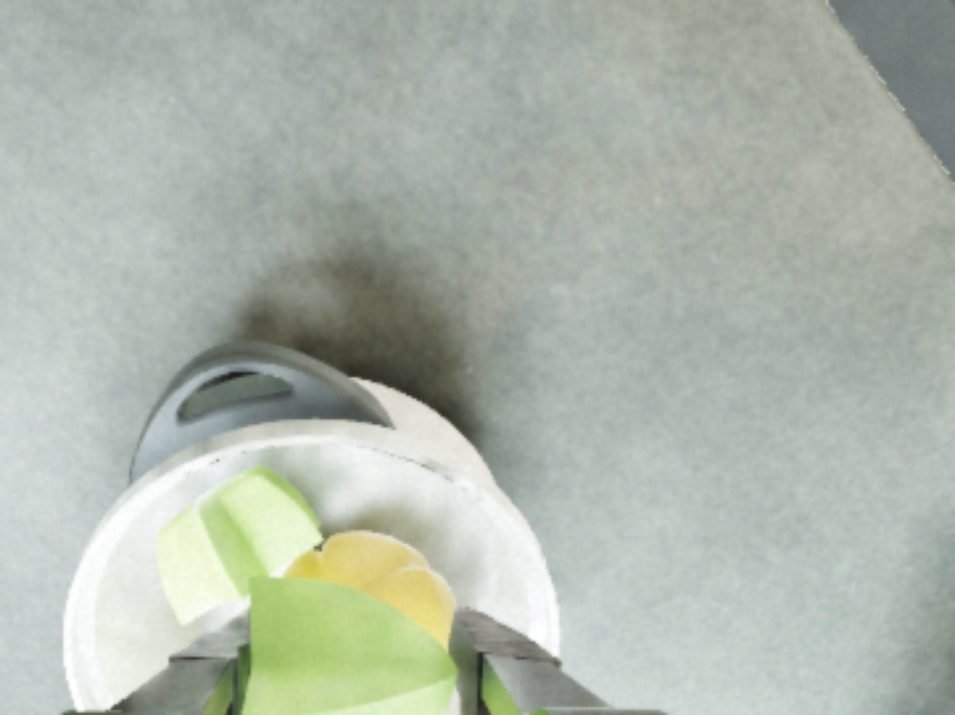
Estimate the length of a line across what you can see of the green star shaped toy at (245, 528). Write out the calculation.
Real span ≈ 4.5 cm
Endpoints: (166, 590), (296, 490)
Span in pixels = √((296 − 166)² + (590 − 490)²) = 164 px
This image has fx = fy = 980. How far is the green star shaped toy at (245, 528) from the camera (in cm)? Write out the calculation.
Depth = focal length × real span / span in pixels = 980 × 4.5 / 164 = 26.9 cm
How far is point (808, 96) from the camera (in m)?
0.25
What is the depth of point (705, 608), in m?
0.30
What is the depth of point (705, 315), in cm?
26.7
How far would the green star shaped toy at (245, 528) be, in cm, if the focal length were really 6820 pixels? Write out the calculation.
Depth = focal length × real span / span in pixels = 6820 × 4.5 / 164 = 187.1 cm
